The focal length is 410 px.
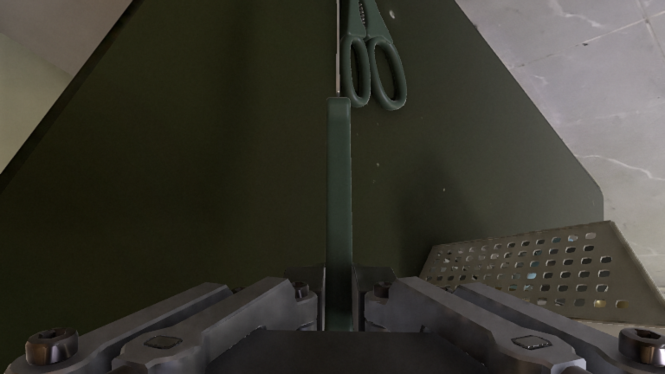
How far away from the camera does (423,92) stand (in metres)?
0.38

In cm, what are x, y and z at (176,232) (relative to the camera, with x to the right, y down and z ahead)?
(-8.1, 2.4, 21.3)

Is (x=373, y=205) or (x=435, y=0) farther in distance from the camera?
(x=435, y=0)

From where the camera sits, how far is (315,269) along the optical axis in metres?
0.13

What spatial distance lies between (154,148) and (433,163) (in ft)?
0.80

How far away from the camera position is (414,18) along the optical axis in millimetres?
390

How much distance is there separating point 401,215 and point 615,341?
0.902 feet

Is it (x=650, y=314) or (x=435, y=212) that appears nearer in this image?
(x=650, y=314)

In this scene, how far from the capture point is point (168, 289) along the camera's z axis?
0.675ft

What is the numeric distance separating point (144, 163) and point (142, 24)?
0.247 feet

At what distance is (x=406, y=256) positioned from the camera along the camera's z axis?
329mm

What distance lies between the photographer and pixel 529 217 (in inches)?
19.06

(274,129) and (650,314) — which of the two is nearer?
(650,314)

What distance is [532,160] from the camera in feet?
1.69

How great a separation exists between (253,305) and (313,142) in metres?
0.21

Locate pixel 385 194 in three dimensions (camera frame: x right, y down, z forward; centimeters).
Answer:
(4.2, 0.6, 32.4)

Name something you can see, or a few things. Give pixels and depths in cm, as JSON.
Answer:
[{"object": "green handled kitchen knife", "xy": [334, 209], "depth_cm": 15.6}, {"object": "green handled kitchen scissors", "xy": [364, 20], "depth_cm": 32.8}]

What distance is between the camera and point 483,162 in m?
0.43
